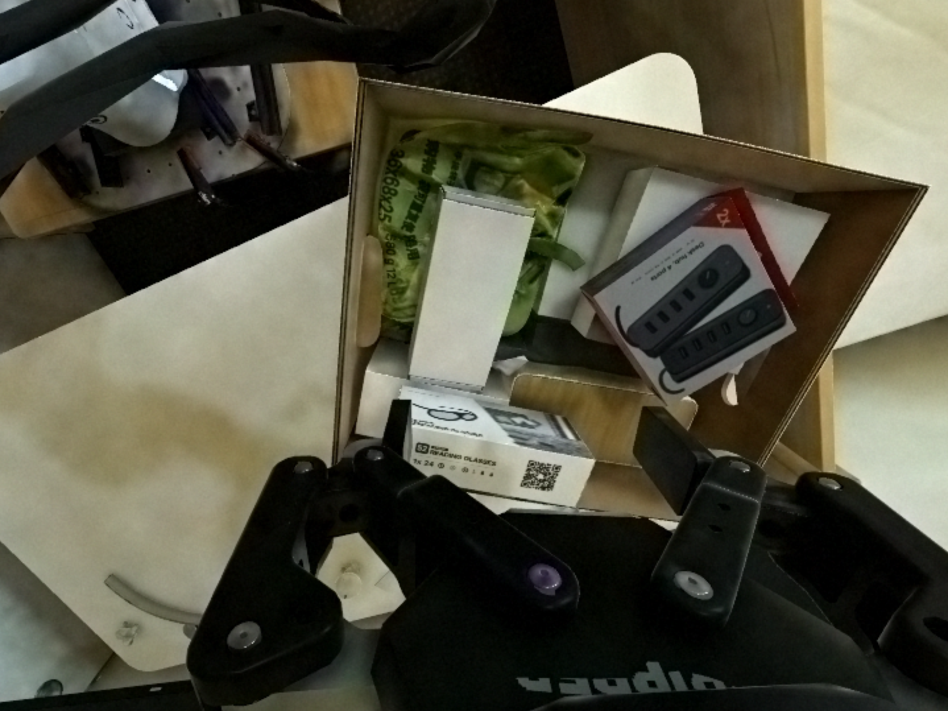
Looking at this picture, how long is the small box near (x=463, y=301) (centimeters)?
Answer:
17.4
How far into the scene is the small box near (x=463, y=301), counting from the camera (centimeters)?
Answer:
36.3
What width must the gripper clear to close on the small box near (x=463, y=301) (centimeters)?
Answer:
8.0
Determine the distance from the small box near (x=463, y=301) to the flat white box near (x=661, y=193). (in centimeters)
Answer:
17.7
